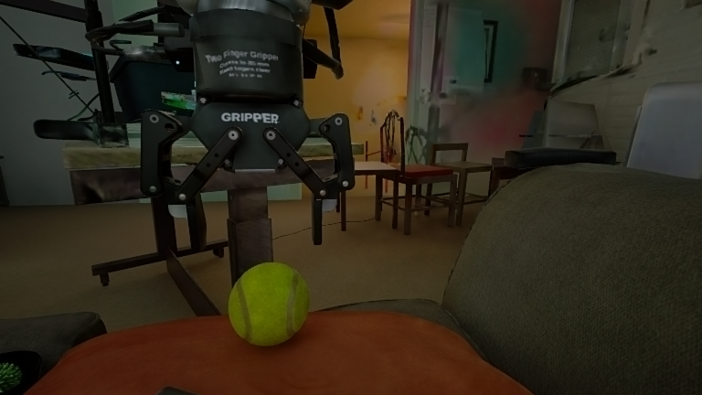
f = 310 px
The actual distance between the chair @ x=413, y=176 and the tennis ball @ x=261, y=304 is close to 2.004 meters.
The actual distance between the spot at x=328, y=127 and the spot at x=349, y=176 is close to 0.041 meters.
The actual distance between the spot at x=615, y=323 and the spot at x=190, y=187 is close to 0.381 meters.
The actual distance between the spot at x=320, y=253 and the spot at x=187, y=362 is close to 1.679 meters.
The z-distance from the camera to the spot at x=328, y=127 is 0.241 meters.
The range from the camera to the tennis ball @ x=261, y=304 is 0.224 meters.
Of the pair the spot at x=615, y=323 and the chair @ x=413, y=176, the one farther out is the chair @ x=413, y=176.
